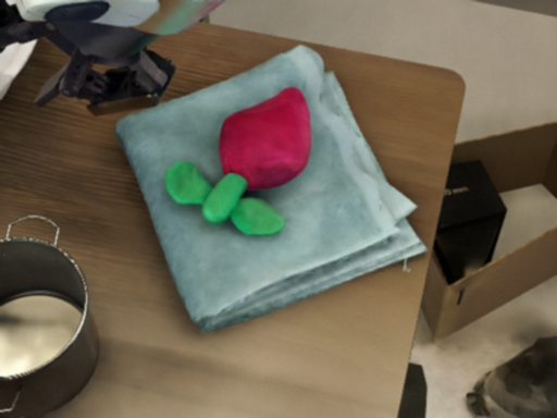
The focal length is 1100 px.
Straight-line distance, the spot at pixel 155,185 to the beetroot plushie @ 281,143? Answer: 96 millimeters
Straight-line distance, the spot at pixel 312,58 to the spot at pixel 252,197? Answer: 120 millimeters
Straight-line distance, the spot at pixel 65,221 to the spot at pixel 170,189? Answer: 84 millimeters
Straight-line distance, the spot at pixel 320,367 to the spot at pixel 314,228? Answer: 95 millimeters
